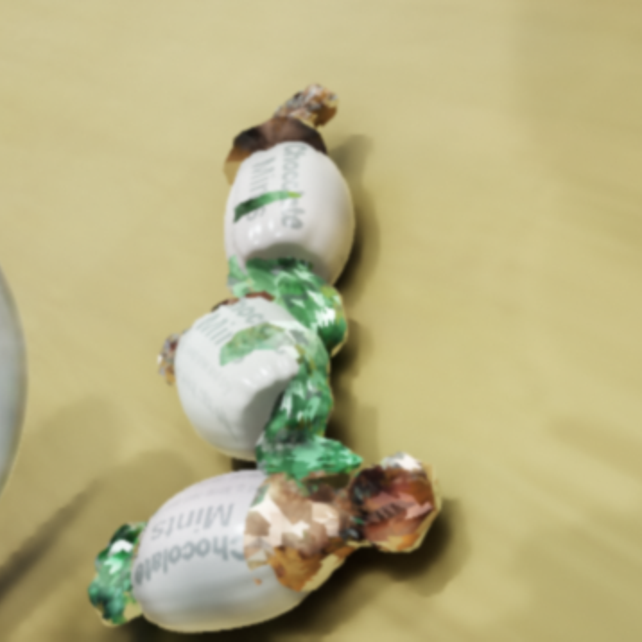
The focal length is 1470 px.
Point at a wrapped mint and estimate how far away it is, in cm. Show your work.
Position in the image: (300, 232)
Edges: (224, 222), (353, 219)
Size in pixels = √((353 - 224)² + (222 - 219)²) = 129 px
Physical size ≈ 1.9 cm
Distance from the camera = focal length × physical size / size in pixels = 1470 × 1.9 / 129 = 21.7 cm
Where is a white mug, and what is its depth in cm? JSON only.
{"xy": [4, 364], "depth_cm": 20.1}
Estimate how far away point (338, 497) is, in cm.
17.6
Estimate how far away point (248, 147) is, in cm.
22.8
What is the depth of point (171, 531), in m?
0.180
